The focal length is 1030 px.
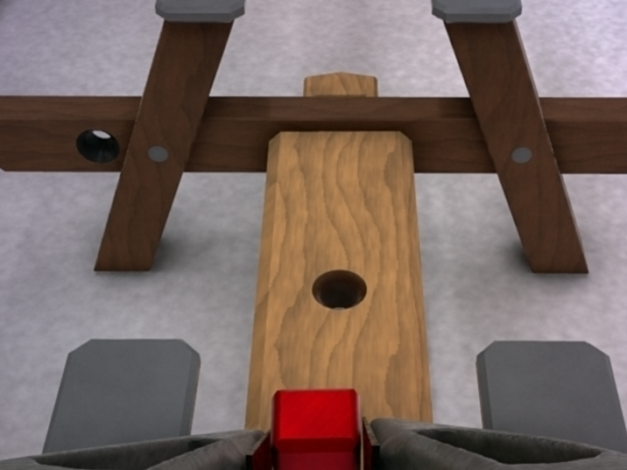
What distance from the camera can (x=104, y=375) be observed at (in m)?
0.154

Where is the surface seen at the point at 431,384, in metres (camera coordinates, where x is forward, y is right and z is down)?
(0.262, 0.030, 0.038)

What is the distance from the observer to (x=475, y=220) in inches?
12.07

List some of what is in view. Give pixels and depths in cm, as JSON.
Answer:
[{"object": "wedge", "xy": [299, 419], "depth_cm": 13.7}, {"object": "trestle", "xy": [550, 129], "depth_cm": 25.8}]

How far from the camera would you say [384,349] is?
20.7cm

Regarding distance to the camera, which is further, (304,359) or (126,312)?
(126,312)

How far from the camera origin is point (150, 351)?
0.515ft

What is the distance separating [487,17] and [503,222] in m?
0.092

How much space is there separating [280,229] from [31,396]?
8.2 cm

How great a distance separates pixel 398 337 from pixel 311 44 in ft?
0.632

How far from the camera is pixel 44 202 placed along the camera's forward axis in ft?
1.041

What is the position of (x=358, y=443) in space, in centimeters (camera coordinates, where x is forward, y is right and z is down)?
(13.6, 0.6, 2.7)

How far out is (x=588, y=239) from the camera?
0.983ft

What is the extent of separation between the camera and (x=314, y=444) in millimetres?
135

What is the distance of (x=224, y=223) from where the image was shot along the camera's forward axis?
0.308 m

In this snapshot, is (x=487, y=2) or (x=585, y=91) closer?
(x=487, y=2)

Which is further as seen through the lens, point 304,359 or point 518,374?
point 304,359

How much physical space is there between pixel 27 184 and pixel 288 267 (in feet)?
0.432
